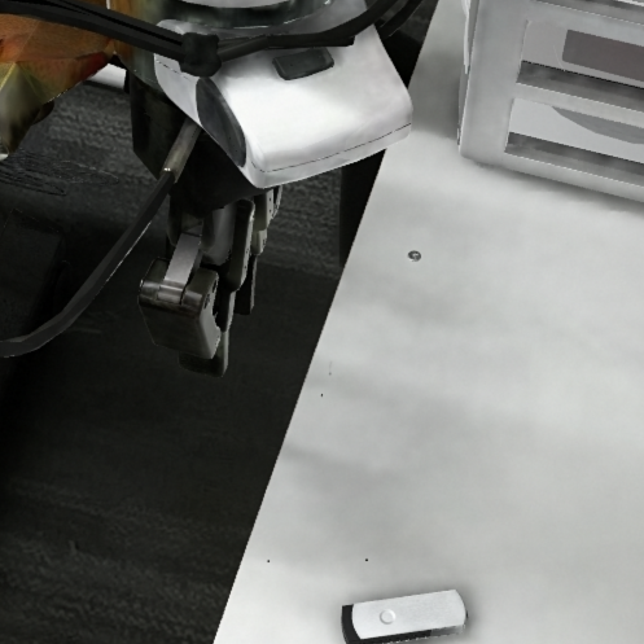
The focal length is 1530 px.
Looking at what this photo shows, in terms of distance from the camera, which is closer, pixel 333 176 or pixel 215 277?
pixel 215 277

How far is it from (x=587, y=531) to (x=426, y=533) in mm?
74

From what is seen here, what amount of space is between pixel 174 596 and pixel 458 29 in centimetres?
87.1

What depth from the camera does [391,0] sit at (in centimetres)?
54.9

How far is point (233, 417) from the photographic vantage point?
68.48 inches

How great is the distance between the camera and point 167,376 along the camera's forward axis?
1.770m

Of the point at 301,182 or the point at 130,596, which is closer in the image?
the point at 130,596

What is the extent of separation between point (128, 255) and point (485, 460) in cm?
118.9

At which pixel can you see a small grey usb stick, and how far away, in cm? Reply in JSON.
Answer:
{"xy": [421, 608], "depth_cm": 67.8}

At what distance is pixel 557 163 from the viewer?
2.724ft

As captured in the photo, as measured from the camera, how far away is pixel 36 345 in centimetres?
49.7

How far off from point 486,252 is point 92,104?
129.5 cm

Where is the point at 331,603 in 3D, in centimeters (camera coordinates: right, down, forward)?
(0.4, 12.6, 68.9)

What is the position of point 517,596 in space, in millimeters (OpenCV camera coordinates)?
(88, 124, 693)

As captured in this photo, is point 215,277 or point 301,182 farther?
point 301,182

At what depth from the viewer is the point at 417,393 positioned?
0.756m

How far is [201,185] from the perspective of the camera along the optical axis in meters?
0.600

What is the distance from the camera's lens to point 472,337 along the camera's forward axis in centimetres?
77.7
